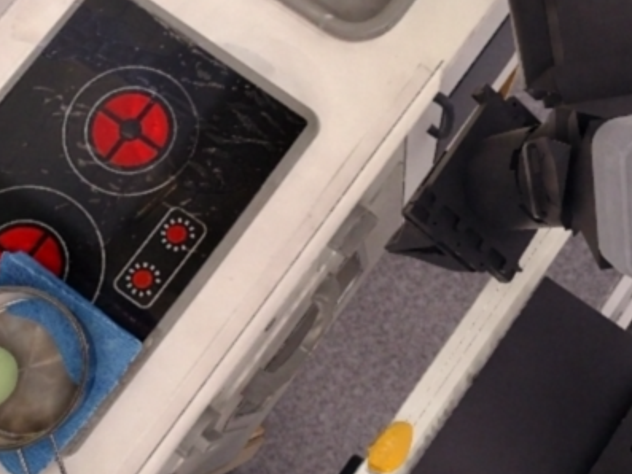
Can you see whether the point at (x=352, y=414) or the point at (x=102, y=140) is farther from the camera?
point at (x=352, y=414)

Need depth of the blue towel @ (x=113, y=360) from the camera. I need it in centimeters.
50.4

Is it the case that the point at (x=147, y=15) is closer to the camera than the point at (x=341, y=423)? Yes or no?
Yes

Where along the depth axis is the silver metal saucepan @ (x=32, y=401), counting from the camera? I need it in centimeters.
50.5

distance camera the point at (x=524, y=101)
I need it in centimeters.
117.8

